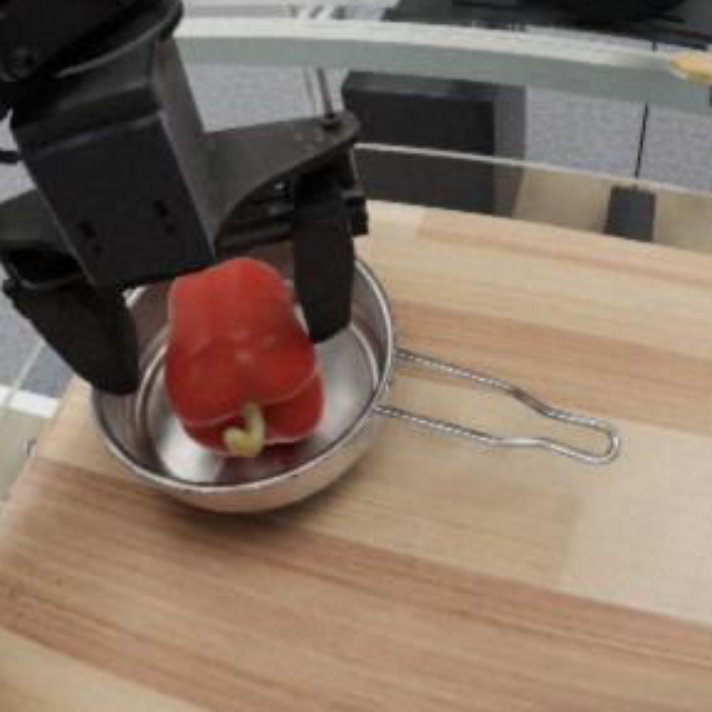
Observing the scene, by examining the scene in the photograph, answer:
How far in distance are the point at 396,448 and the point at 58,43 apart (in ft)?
0.525

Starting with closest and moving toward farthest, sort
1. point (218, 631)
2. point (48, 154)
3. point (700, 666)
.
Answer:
point (48, 154), point (700, 666), point (218, 631)

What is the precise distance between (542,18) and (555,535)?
0.272m

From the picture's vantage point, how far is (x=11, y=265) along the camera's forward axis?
195 millimetres

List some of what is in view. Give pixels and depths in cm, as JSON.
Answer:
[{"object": "red bell pepper", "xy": [243, 391], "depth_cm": 22.4}]

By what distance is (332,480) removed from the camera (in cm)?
23.8

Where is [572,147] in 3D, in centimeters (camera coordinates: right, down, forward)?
(34.2, -33.5, 121.6)

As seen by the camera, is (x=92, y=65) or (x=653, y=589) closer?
(x=92, y=65)

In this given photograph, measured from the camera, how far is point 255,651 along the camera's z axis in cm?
21.3

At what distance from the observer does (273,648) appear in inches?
8.40

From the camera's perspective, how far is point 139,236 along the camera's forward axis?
156 mm

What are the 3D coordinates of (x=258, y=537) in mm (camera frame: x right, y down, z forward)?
(-29, 54, 235)

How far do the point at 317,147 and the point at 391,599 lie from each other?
0.124 meters

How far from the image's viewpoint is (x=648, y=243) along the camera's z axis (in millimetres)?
283

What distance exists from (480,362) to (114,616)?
14.2 centimetres

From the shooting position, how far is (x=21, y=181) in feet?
4.535

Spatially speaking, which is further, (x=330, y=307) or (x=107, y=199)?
(x=330, y=307)

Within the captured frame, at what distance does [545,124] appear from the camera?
1.257m
